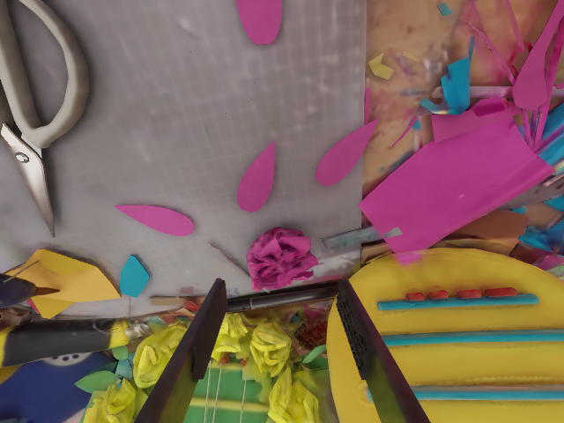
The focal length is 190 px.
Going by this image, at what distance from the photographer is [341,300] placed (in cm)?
13.1

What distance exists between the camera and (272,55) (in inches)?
4.92

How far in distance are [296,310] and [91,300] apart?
23.0cm

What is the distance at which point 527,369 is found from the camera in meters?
0.15

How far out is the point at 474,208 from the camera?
0.17m

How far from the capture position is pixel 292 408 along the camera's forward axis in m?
0.17

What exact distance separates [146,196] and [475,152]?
0.905ft

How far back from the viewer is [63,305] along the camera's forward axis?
0.664 feet

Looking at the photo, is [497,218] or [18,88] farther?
[497,218]

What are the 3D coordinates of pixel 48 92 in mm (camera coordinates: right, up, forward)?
(-153, 78, 125)

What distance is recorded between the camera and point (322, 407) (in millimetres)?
180

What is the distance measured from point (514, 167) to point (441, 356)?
166 mm

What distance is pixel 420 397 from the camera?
0.15 m

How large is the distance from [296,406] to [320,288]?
0.347 feet

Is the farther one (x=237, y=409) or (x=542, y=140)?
(x=237, y=409)

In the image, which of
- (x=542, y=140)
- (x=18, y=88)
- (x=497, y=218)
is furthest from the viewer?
(x=497, y=218)

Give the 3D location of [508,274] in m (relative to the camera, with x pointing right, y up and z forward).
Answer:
(0.208, -0.058, 0.176)
